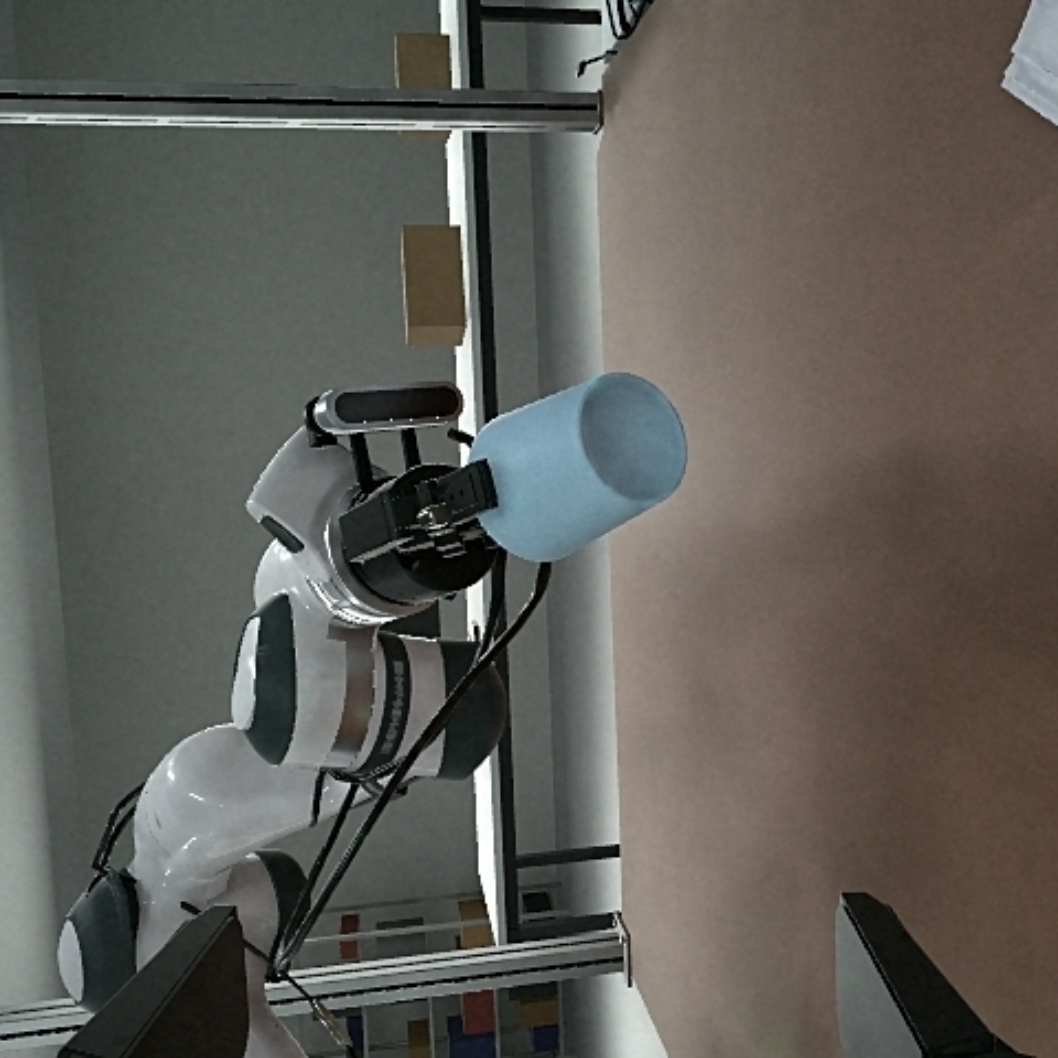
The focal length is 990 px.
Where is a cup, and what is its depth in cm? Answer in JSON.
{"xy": [556, 497], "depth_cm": 41.7}
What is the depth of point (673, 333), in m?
1.01
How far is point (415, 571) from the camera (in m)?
0.54
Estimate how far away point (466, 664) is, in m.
0.68
